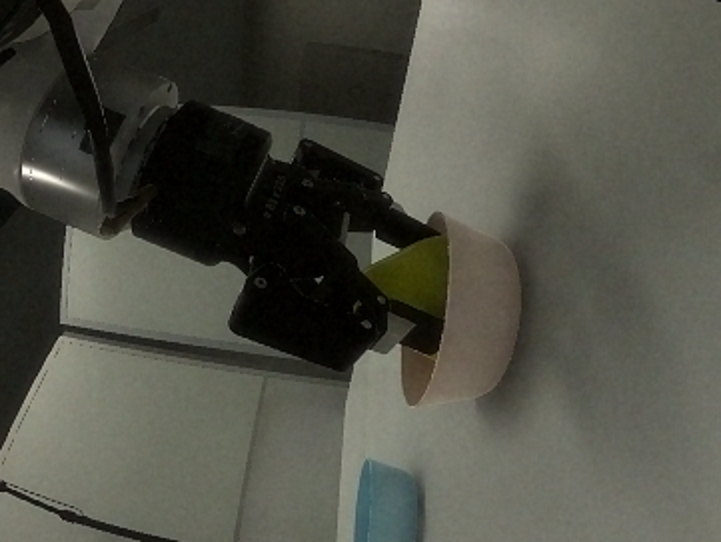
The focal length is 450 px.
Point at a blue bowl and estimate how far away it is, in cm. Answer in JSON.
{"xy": [394, 511], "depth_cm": 36.5}
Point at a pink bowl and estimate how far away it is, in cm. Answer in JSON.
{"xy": [474, 323], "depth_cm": 21.4}
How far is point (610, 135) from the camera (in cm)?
15.3
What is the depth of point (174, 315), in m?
1.662
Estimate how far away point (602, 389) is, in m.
0.147
